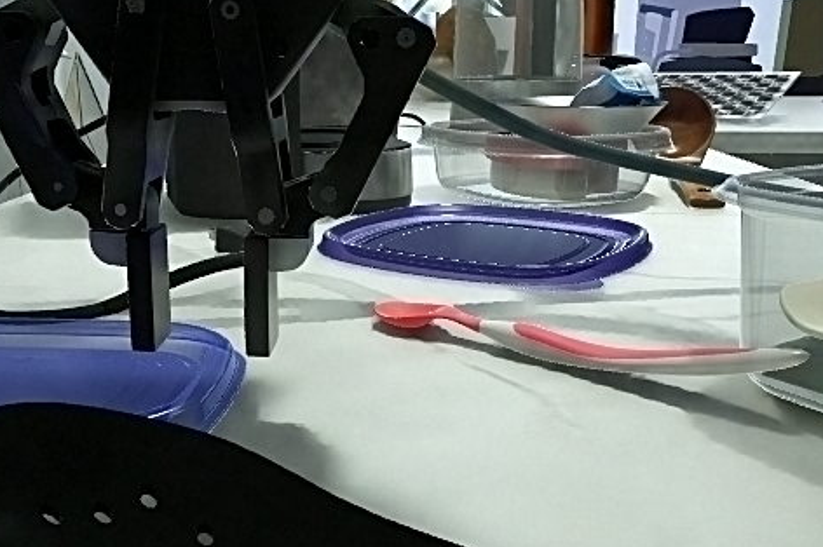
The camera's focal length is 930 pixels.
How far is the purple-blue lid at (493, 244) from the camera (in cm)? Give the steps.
Real size: about 17.4 cm
Edges: (329, 226), (641, 261)
Apparent size = sqrt((641 - 329)^2 + (261 - 226)^2) = 314 px
Depth = focal length * real size / apparent size = 930 * 17.4 / 314 = 51.5 cm
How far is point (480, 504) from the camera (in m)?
0.231
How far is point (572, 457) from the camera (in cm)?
25.7
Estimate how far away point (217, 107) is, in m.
0.261
